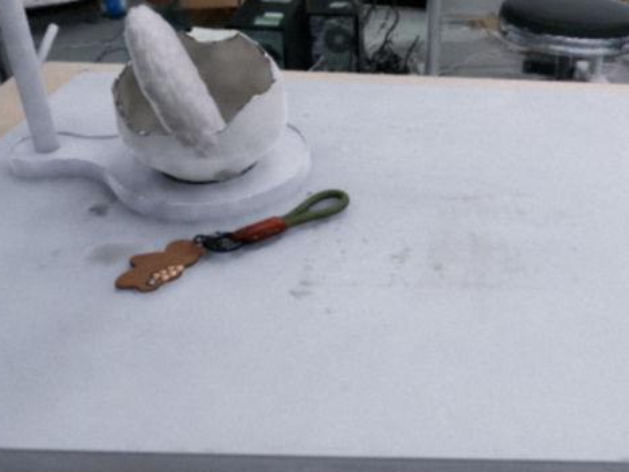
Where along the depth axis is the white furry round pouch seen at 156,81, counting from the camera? approx. 19.6 inches
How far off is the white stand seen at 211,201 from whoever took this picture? approx. 22.1 inches
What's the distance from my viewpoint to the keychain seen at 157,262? approx. 20.2 inches
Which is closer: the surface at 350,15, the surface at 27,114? the surface at 27,114
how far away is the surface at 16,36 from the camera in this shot approx. 22.8 inches
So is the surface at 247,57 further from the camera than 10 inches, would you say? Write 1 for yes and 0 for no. 1
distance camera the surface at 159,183 approx. 23.2 inches
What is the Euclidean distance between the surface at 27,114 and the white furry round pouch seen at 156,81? approx. 7.0 inches
